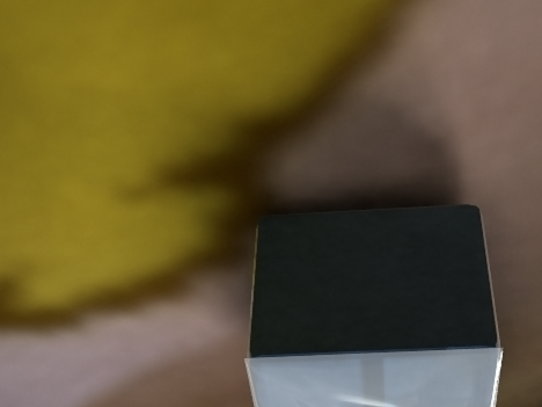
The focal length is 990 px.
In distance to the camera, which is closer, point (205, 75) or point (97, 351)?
point (205, 75)

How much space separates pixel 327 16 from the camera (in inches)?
4.10

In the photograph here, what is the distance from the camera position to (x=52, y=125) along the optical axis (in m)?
0.116

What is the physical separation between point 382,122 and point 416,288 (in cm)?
2.0

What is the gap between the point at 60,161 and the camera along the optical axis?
0.121 meters

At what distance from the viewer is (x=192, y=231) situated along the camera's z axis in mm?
131

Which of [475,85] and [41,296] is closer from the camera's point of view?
[475,85]

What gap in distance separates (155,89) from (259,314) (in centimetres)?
2.8

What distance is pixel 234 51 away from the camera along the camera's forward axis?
4.19 inches

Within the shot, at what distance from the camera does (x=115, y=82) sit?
0.109m

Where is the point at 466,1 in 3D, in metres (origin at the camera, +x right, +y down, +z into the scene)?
(0.021, -0.022, 0.105)

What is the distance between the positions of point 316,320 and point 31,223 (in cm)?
4.4

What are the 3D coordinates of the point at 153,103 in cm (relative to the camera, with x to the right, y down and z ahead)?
(-1.3, -1.1, 11.1)

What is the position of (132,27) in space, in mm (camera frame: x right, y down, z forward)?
(-15, -19, 104)

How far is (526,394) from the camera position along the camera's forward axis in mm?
157

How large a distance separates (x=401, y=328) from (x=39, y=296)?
0.062 metres

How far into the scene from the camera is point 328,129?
11.6cm

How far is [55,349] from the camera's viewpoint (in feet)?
0.519
